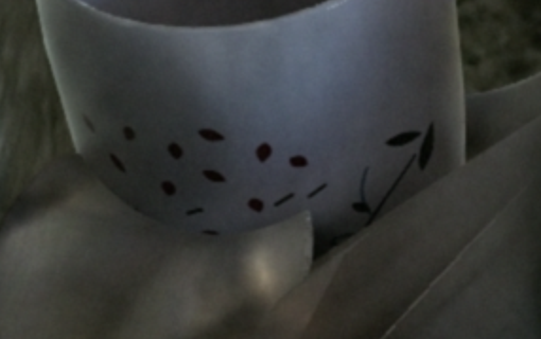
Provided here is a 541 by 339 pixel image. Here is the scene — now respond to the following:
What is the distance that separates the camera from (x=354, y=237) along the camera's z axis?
1.244 feet

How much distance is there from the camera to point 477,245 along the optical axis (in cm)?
35.6

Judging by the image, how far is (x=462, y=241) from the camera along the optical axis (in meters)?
0.360

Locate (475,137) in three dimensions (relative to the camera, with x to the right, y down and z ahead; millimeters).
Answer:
(48, -8, 427)

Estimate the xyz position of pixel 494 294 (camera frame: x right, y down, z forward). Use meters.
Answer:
(0.044, 0.024, 0.353)

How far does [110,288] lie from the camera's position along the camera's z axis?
39.4 centimetres

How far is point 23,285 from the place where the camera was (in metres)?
0.401

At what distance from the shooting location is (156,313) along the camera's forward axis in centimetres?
39.0

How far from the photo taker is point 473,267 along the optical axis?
357 mm

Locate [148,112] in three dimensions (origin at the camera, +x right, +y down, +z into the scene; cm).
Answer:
(-2.5, -1.2, 37.0)

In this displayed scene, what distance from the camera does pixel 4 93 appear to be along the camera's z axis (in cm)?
41.9

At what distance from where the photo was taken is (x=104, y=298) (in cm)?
39.4
